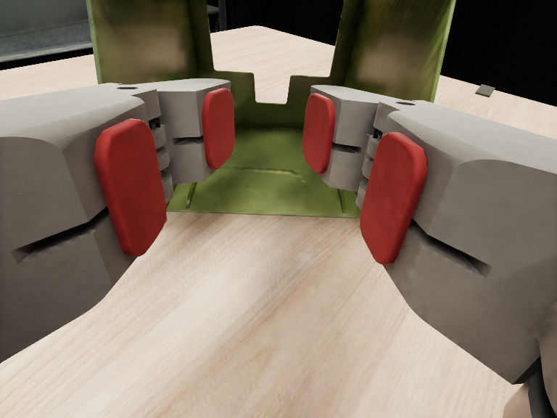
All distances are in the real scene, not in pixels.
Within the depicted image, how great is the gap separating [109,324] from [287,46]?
51.3 centimetres

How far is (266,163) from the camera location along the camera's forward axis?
0.226 metres

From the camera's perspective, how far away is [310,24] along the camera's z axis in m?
1.401

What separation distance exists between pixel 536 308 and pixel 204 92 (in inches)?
4.17

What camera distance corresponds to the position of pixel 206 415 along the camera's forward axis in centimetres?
10.7

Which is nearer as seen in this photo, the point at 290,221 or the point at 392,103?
the point at 392,103

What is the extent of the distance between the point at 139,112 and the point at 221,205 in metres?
0.126

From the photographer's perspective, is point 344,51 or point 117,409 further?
point 344,51

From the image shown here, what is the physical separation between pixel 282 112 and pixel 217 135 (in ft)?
0.549

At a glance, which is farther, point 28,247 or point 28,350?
point 28,350

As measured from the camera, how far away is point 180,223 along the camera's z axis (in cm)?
17.7

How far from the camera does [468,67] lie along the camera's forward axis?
1065 mm

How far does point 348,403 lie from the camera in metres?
0.113

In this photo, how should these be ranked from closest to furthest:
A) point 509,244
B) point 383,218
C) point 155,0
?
point 509,244
point 383,218
point 155,0

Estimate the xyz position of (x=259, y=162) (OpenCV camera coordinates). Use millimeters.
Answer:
(-16, -39, 226)

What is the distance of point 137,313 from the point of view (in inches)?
5.27

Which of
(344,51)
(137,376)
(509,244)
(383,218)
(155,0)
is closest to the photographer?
(509,244)

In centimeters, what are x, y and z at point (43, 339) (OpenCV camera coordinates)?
(-10.9, 6.1, 12.3)

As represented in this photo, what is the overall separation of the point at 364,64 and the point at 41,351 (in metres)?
0.249

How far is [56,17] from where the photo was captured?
1.348 meters

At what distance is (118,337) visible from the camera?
126 mm

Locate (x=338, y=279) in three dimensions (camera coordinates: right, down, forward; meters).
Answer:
(0.035, 0.041, 0.154)

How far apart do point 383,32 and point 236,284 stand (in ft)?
0.574
